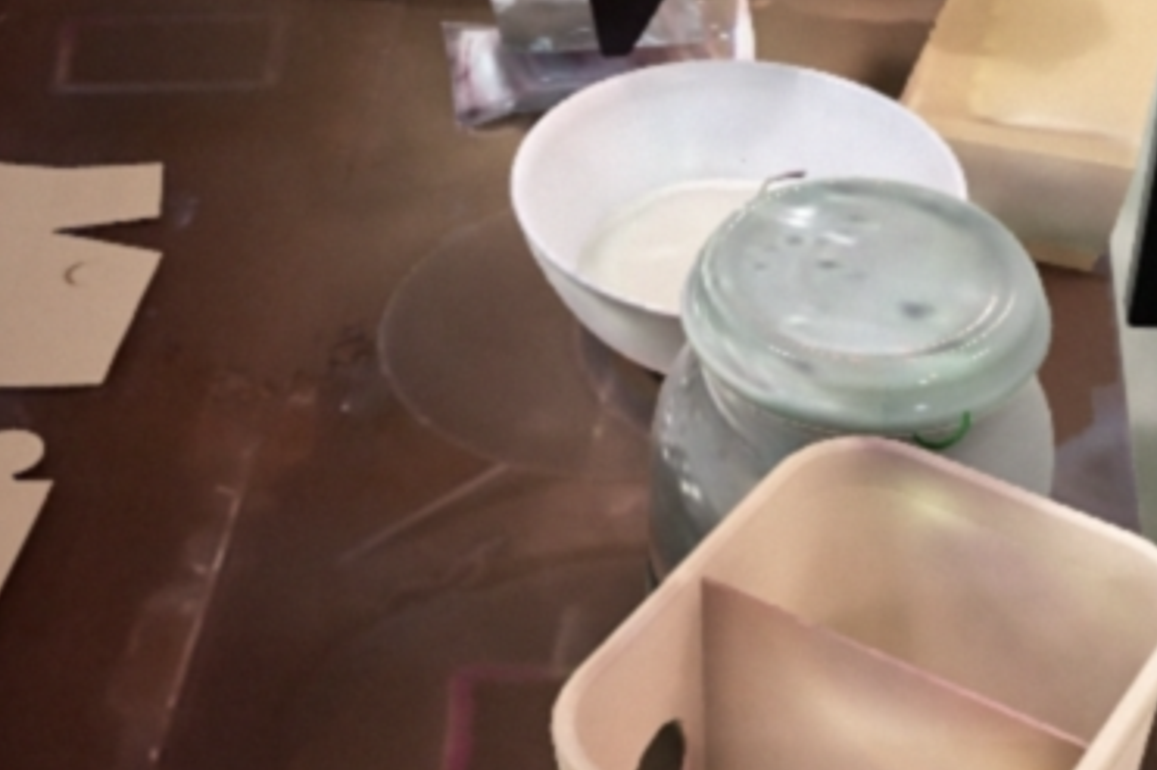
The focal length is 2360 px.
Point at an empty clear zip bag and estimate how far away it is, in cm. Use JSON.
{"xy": [516, 10], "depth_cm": 89.0}
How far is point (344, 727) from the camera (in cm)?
63.3
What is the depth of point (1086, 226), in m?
0.806
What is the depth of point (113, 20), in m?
0.910
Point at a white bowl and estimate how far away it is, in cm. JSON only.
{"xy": [821, 132], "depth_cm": 81.2}
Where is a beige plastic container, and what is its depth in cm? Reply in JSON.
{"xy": [877, 746], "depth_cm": 49.9}
